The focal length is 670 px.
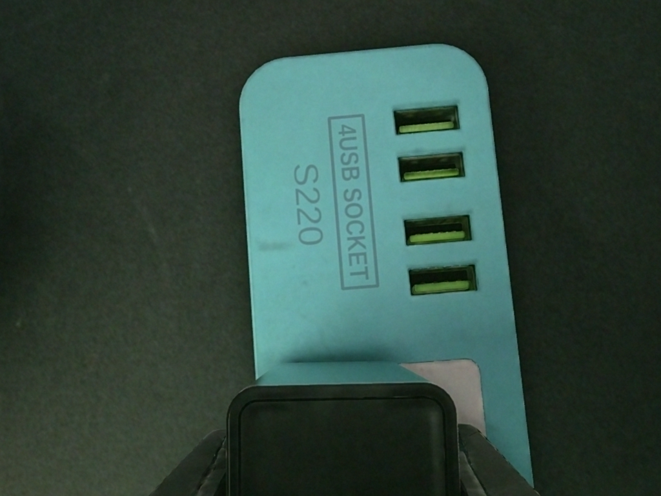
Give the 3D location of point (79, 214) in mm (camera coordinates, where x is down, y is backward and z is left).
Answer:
(-8, -162, 61)

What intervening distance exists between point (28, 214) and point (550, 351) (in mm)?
129

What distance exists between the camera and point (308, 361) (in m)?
0.124

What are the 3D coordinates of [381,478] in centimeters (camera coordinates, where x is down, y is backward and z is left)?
(2.5, -7.3, -0.6)

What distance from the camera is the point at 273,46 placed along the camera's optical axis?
166 mm

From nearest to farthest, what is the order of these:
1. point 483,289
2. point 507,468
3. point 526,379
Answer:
point 507,468, point 483,289, point 526,379

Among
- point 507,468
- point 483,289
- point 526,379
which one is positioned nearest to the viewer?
point 507,468

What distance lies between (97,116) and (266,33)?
0.047 metres

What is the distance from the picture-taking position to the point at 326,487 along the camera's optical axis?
0.240ft

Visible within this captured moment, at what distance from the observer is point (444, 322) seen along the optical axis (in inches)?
4.87

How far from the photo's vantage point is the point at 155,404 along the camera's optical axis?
0.508 feet

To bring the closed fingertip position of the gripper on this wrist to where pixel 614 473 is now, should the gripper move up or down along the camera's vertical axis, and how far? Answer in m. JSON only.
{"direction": "down", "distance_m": 0.018}

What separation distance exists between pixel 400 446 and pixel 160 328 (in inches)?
3.79

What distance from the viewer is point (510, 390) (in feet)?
0.399

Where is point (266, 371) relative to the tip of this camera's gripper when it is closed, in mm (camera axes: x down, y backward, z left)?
(-9, -26, 13)

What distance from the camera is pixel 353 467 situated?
74 mm

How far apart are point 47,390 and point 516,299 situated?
0.112 meters

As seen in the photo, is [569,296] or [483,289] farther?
[569,296]

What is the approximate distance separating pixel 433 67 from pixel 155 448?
0.104 meters

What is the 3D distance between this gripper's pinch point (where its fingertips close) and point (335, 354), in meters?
0.029

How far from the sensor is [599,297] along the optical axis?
0.154m

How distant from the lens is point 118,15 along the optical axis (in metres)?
0.169

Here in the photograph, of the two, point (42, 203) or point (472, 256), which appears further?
point (42, 203)

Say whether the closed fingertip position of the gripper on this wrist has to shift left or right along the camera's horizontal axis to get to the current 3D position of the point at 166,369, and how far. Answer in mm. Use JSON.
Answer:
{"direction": "left", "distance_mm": 40}

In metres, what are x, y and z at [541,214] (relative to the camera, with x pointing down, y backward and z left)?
(-0.008, -0.157, -0.050)

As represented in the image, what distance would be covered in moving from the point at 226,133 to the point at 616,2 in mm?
101

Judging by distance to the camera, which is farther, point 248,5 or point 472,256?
point 248,5
